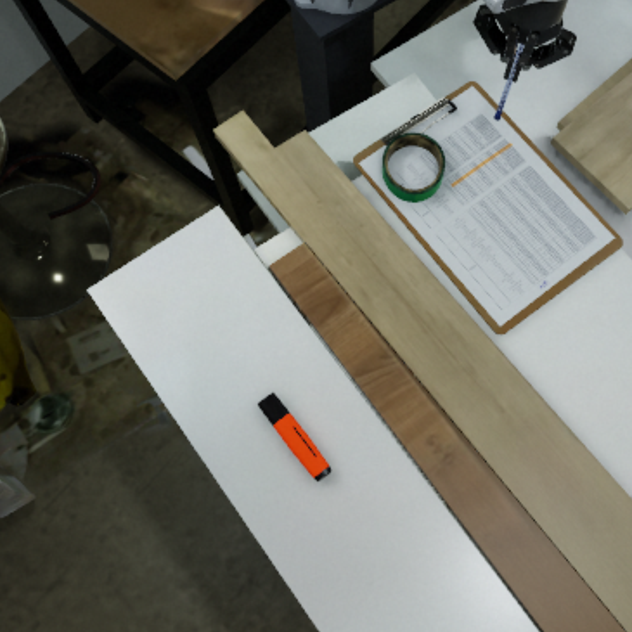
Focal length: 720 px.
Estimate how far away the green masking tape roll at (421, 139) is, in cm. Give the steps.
Real span ≈ 9.9 cm
Opposite edges: (413, 133), (413, 202)
Apparent span = 202 - 133 = 69 px
Distance from the camera = focal length × real span / apparent span = 720 × 9.9 / 69 = 103.3 cm
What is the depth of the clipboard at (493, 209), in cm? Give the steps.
Real span ≈ 32.1 cm
Opposite edges: (415, 115), (562, 291)
Apparent span = √((562 - 415)² + (291 - 115)²) = 229 px
Distance from the camera = focal length × real span / apparent span = 720 × 32.1 / 229 = 100.9 cm
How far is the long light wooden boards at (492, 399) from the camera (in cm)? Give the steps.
Real span ≈ 10.6 cm
Opposite edges: (458, 429), (521, 374)
Apparent span = √((521 - 458)² + (429 - 374)²) = 84 px
Distance from the camera = focal length × real span / apparent span = 720 × 10.6 / 84 = 90.9 cm
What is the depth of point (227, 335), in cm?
89.0
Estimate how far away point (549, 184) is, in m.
1.00
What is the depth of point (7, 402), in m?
1.81
